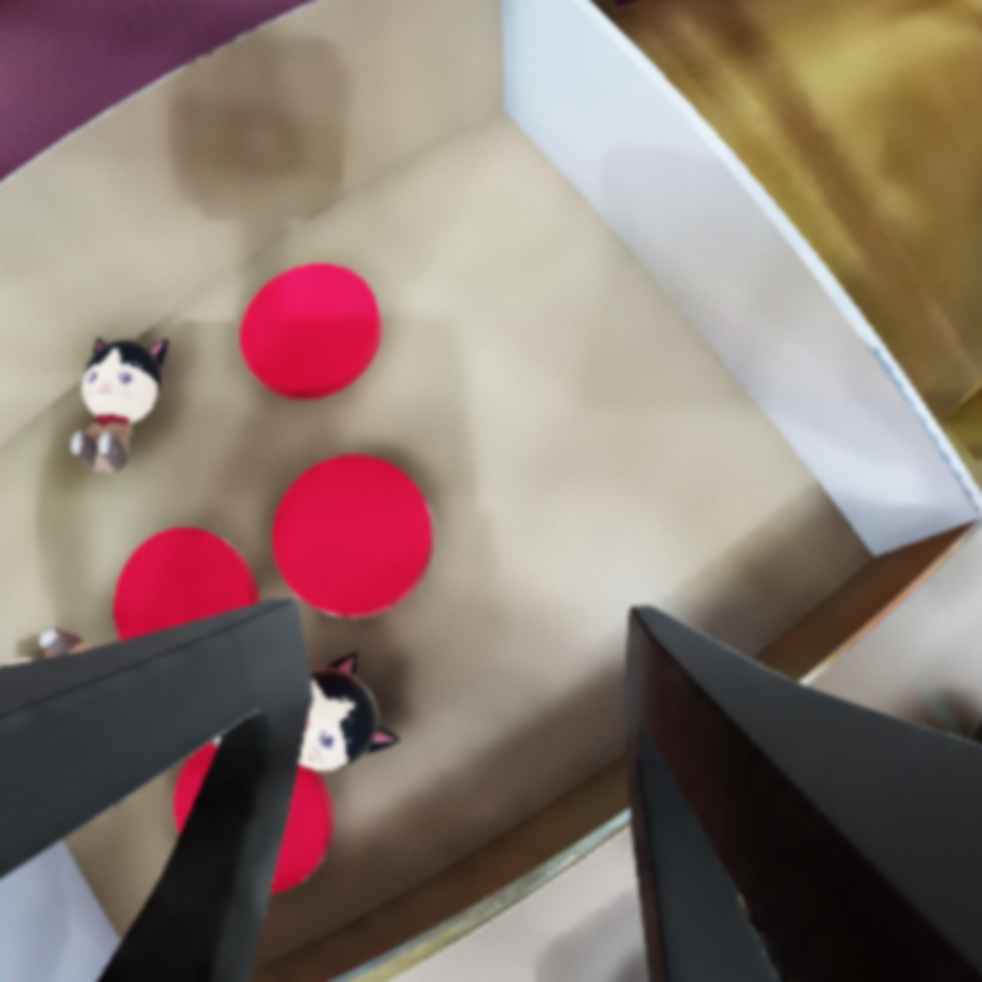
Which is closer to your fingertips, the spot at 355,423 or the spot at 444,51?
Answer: Considering the spot at 355,423 and the spot at 444,51, the one nearest the gripper tips turns out to be the spot at 355,423.
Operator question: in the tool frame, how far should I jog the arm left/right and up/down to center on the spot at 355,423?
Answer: The in-plane displacement from the gripper axis to the spot at 355,423 amounts to 4.7 cm to the left and 1.2 cm down.
